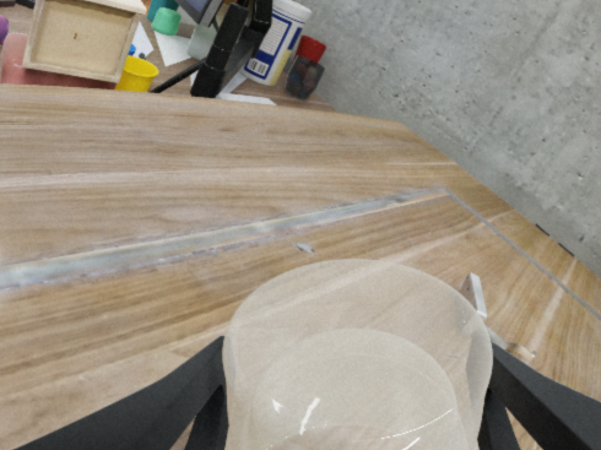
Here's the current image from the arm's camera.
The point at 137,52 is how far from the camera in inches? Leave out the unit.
33.2
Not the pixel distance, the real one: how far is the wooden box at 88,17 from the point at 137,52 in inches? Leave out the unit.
16.0
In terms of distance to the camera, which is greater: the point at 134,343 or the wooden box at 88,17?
wooden box at 88,17
